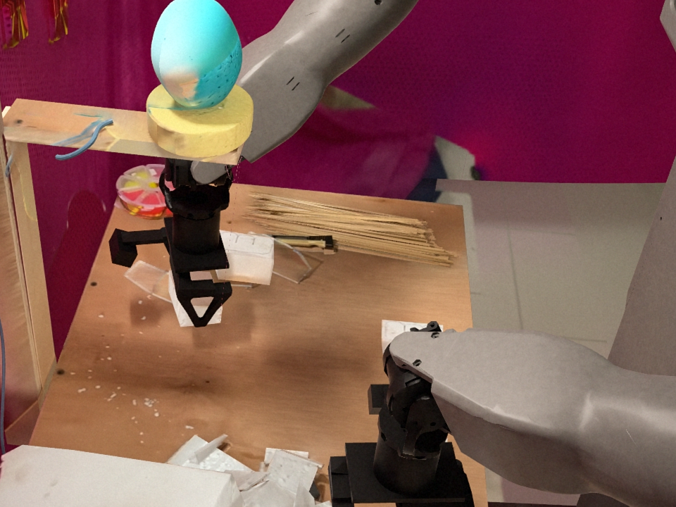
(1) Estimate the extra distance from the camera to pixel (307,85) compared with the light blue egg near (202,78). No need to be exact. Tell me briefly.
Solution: Pixel (307,85) sits 21 cm further back.
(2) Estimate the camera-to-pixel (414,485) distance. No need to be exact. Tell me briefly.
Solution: 90 cm, roughly.
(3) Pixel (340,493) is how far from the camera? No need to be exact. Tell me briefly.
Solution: Maybe 93 cm.
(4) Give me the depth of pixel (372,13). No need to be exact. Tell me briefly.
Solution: 110 cm or so.
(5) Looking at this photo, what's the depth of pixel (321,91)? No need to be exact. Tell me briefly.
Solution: Depth: 113 cm.
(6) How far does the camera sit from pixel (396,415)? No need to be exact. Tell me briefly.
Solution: Its depth is about 83 cm.
